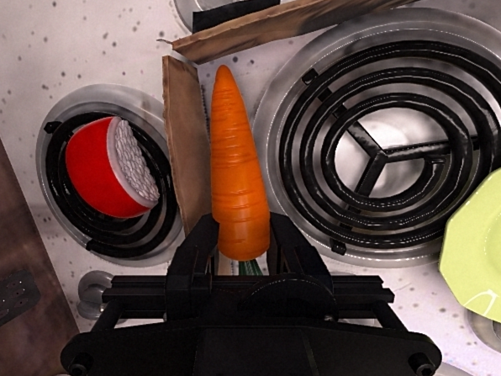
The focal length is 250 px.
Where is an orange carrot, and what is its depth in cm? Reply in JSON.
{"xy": [247, 196], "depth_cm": 11.1}
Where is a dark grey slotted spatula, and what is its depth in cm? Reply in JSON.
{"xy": [23, 283], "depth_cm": 17.4}
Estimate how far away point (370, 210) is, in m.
0.12
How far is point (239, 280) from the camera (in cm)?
9.1
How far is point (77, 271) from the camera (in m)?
0.21
